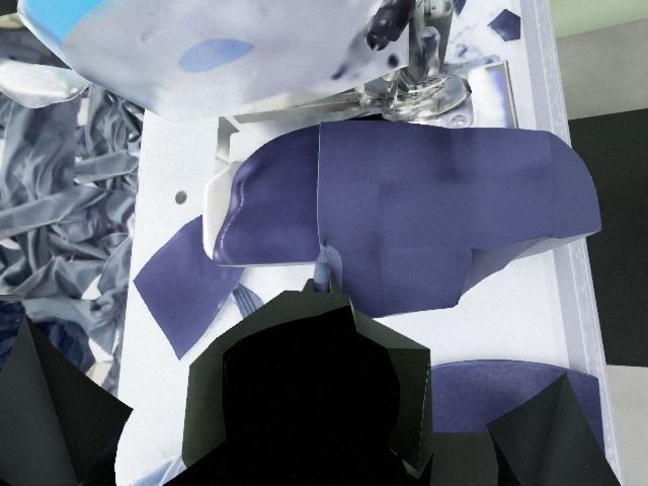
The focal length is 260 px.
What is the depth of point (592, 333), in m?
0.217
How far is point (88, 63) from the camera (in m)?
0.091
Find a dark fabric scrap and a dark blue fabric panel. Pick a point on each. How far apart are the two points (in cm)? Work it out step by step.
Dark fabric scrap: pixel (509, 24), depth ~ 26.0 cm
Dark blue fabric panel: pixel (448, 190), depth ~ 14.4 cm
Offset across the image ~ 22.4 cm
Depth offset = 26.0 - 14.4 = 11.6 cm
Distance = sqrt(offset across the image**2 + depth offset**2) = sqrt(22.4**2 + 11.6**2) = 25.2 cm
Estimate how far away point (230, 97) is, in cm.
11.4
